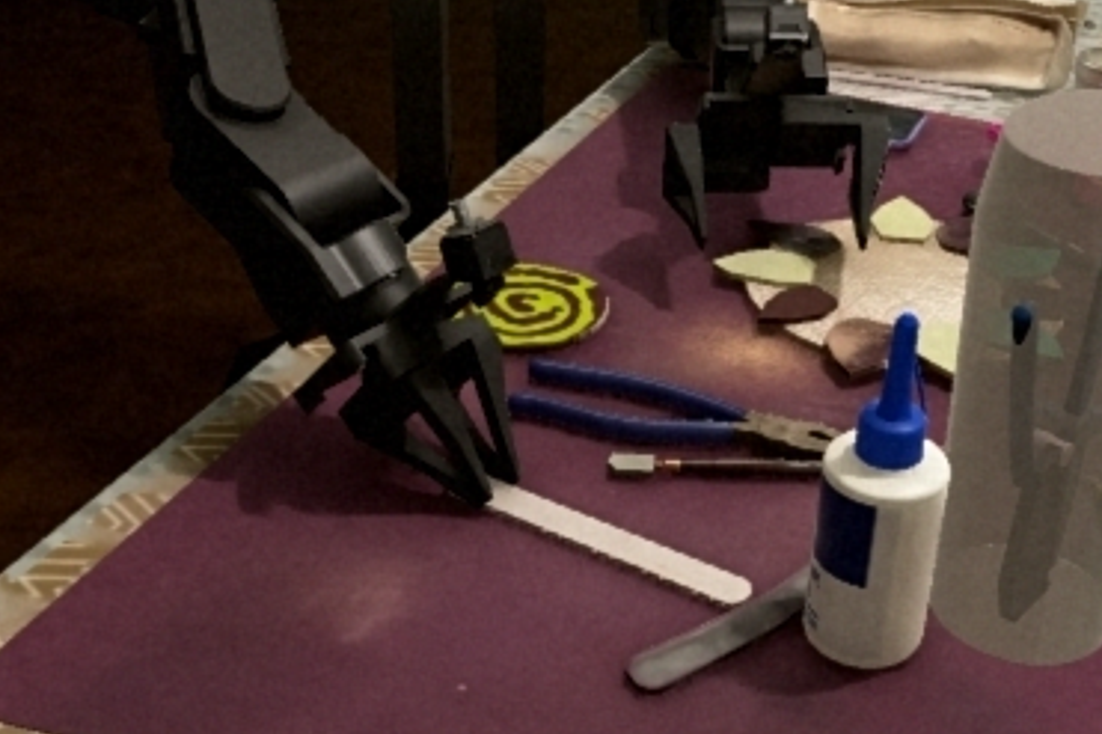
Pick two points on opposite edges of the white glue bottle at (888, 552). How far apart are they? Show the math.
True span ≈ 5.6 cm
Edge pixels: (811, 543), (935, 559)
Apparent span = √((935 - 811)² + (559 - 543)²) = 125 px
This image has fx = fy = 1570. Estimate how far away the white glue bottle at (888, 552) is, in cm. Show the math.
Depth = focal length · true span / apparent span = 1570 · 5.6 / 125 = 70.3 cm
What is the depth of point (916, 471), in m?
0.681
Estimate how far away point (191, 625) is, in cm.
71.7
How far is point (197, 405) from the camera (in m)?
2.218
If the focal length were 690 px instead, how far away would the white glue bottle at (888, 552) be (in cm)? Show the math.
Depth = focal length · true span / apparent span = 690 · 5.6 / 125 = 30.9 cm
